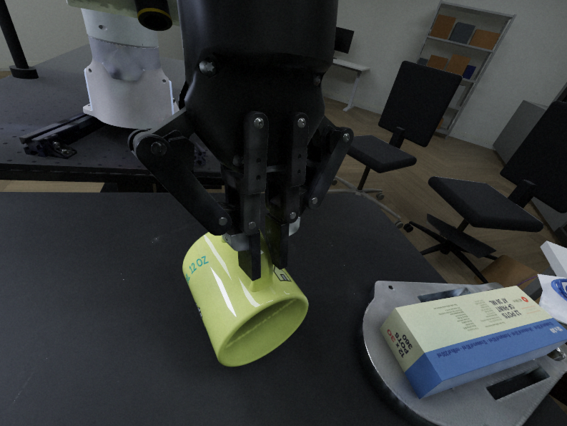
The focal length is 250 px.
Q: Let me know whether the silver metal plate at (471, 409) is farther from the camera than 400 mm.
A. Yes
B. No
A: B
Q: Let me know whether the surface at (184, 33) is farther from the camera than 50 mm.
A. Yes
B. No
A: A
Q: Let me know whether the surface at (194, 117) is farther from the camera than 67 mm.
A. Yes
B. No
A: A
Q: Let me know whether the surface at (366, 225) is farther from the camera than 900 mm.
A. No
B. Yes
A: A
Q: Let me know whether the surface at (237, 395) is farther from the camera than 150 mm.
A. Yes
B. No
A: A
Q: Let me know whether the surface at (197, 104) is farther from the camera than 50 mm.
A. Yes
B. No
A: A
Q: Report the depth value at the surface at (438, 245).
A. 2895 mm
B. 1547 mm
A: B
